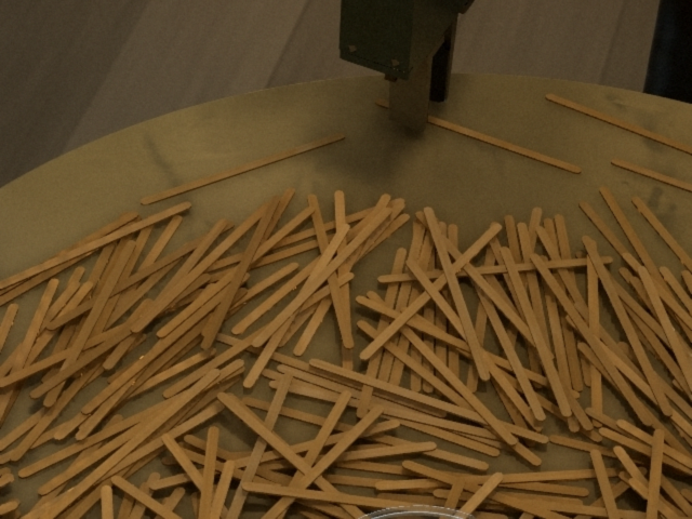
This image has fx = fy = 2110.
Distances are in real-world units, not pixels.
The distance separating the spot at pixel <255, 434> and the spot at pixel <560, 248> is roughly 0.23 metres.
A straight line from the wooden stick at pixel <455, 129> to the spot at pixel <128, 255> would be 0.23 metres long.
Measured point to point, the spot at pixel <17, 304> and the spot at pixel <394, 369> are 0.21 metres apart.
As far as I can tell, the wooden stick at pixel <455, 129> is 1.30 metres from the camera.
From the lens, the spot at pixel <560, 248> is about 1.23 metres away.
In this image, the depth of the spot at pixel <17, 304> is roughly 1.18 metres.
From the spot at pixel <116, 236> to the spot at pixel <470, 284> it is 0.21 metres.
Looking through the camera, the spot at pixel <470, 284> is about 1.21 metres away.
